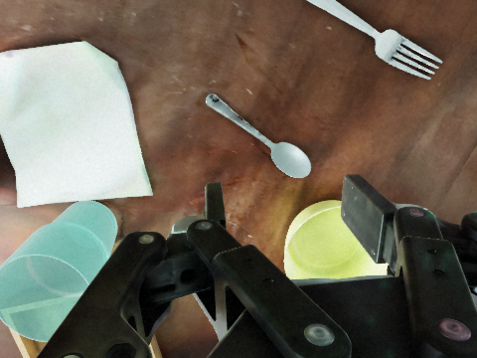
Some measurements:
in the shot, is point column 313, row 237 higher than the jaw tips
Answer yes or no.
no
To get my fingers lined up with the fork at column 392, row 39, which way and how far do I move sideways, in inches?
right: 6.1 inches
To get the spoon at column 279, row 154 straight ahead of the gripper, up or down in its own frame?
down
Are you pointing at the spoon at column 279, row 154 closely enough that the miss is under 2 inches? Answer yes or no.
no
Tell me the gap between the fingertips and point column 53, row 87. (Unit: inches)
12.0 inches
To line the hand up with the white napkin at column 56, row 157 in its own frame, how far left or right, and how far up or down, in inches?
left: 7.5 inches; down: 2.4 inches
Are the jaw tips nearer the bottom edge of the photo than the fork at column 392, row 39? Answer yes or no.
yes
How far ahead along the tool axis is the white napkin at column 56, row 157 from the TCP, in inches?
9.4 inches
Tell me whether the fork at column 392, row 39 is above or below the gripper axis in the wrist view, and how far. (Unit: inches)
up: 2.3 inches
